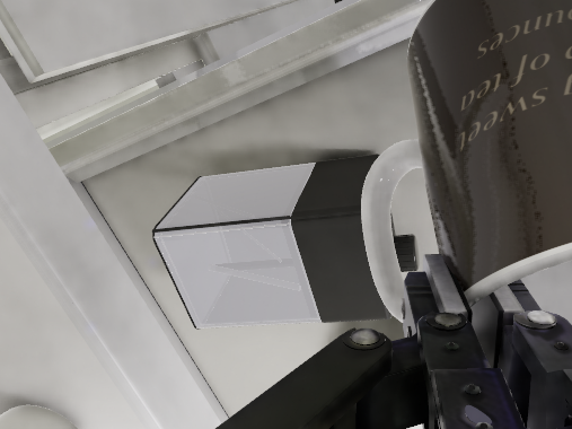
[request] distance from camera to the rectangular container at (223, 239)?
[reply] 341 mm from the camera.
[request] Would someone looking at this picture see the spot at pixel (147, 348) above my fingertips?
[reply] No.
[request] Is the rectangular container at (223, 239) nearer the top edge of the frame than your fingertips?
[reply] Yes.
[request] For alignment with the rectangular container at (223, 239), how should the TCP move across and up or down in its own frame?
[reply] Shift 104 mm to the left and 53 mm down.
